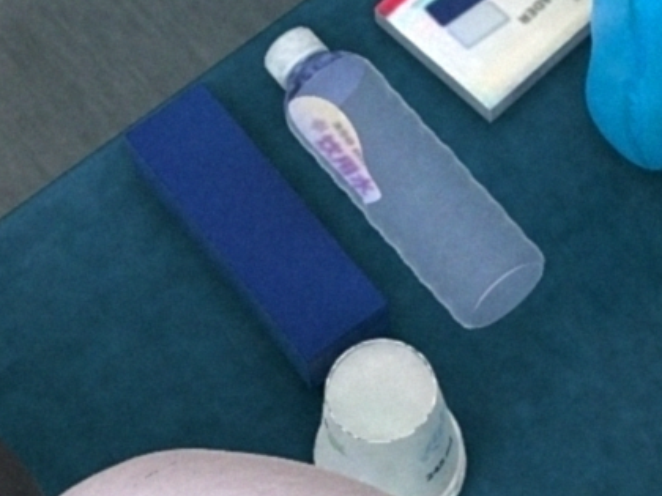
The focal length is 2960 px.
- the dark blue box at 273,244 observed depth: 151 cm.
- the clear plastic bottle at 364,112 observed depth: 152 cm.
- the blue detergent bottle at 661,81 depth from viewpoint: 145 cm.
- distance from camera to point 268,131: 158 cm.
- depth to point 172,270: 155 cm.
